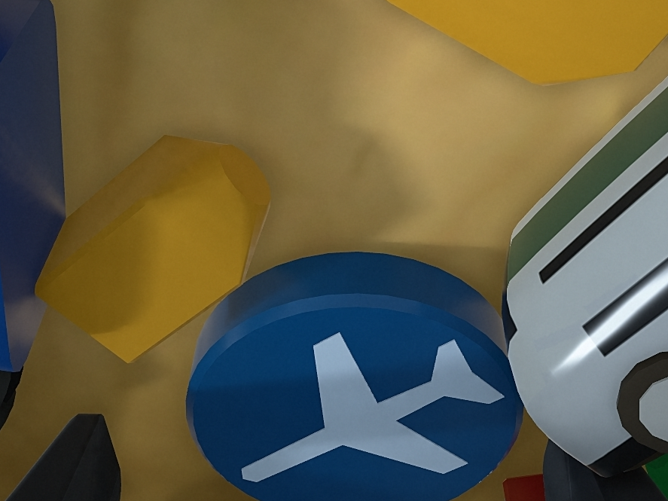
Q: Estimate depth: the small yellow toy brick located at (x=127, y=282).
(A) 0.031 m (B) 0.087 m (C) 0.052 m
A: (B) 0.087 m
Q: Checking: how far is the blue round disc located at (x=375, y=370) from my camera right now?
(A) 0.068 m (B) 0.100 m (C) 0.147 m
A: (B) 0.100 m
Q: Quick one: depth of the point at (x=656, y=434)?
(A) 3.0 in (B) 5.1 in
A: (A) 3.0 in
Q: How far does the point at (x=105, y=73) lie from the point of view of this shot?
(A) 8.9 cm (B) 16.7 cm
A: (A) 8.9 cm
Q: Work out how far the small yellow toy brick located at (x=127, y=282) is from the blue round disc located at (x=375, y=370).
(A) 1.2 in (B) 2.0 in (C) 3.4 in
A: (A) 1.2 in
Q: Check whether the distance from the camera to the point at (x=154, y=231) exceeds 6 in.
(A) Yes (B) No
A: (B) No
